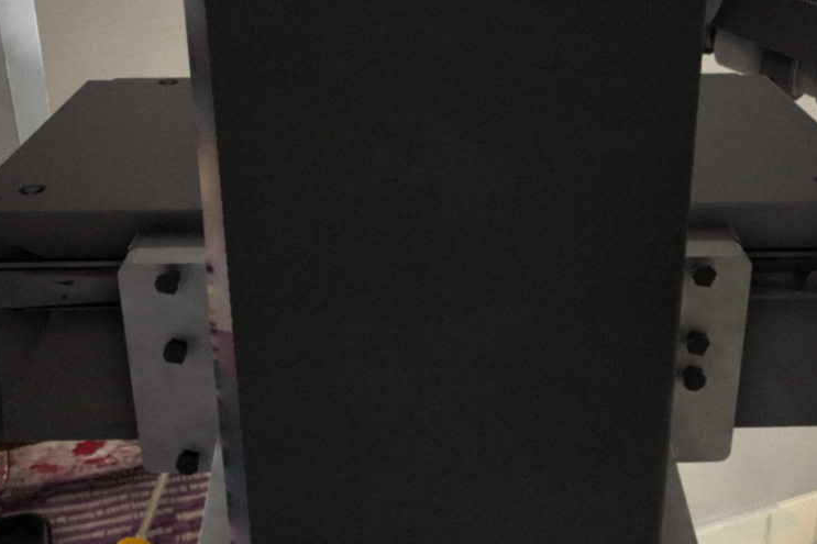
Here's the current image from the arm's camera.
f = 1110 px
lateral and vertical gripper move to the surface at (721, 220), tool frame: Right: 1.9 inches, down: 1.4 inches.
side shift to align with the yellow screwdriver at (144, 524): Left: 3.7 inches.
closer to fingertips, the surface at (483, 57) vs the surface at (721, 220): The surface at (483, 57).
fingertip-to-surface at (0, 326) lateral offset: Left: 2.8 inches.
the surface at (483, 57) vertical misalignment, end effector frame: Up: 0.6 inches.
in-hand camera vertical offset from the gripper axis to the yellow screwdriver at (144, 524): Down: 8.0 inches.
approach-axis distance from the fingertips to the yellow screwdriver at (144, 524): 9.2 inches.
